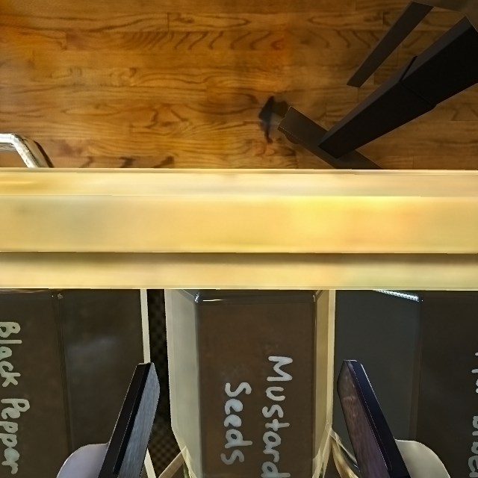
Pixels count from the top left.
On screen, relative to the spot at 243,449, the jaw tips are higher.
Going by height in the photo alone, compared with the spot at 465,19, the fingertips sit lower.
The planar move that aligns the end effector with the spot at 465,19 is 259 millimetres right and 163 millimetres up.
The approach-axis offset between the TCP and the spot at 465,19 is 321 millimetres.
